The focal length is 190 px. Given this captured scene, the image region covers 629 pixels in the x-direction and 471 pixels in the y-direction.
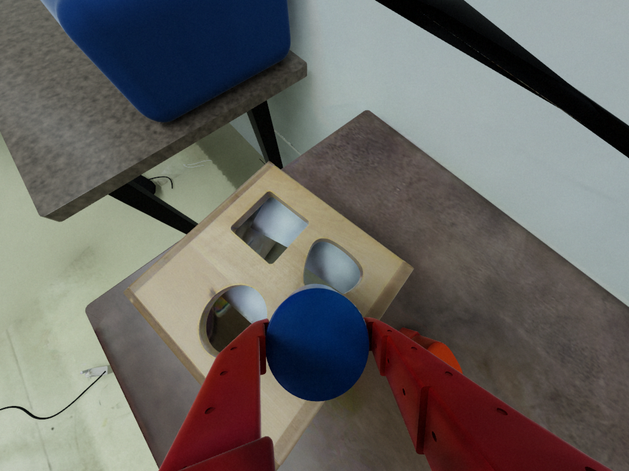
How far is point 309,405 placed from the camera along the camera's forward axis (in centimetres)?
10.5

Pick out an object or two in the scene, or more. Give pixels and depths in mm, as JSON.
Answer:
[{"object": "blue cylinder", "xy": [301, 348], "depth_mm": 66}]

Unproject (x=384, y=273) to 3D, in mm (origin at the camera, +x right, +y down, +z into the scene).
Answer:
(47, 25, 127)

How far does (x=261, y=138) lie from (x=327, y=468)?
0.778m

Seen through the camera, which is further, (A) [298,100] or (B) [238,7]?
(A) [298,100]

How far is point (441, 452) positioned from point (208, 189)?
1.338 metres

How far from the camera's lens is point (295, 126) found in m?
0.661

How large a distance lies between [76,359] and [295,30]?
151.7 cm

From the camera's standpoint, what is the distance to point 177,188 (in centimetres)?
115.3

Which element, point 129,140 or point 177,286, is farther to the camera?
point 129,140

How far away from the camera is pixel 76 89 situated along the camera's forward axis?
14.99 inches

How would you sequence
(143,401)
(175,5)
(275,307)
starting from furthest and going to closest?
1. (175,5)
2. (143,401)
3. (275,307)

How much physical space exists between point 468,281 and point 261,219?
28.6cm

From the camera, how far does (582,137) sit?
207 millimetres

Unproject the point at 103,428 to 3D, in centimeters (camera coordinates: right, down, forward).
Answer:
(-87.4, 80.0, 78.9)

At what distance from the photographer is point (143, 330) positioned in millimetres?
242

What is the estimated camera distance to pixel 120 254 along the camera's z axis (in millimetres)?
1023

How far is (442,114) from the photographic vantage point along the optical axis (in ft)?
0.967
